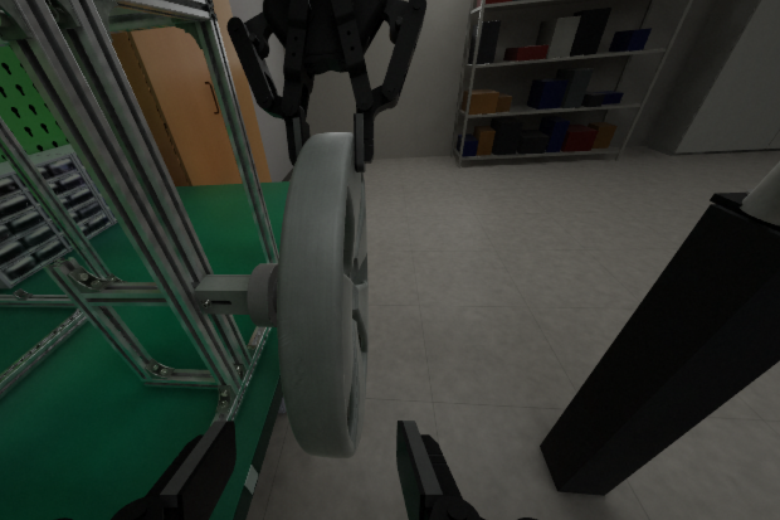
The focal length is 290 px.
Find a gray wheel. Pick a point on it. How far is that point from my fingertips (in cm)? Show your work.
Where the fingertips would meet: at (316, 440), depth ≈ 12.1 cm
Gray wheel: at (327, 380), depth ≈ 15.8 cm
Forward = object depth - fingertip depth = 15.8 - 12.1 = 3.7 cm
Right of the fingertips ≈ 0.2 cm
Down from the fingertips ≈ -1.1 cm
Total distance = √(forward² + right² + down²) = √(3.7² + 0.2² + (-1.1)²) = 3.9 cm
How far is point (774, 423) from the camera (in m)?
1.065
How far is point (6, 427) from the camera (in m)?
0.401
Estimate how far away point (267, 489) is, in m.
1.021
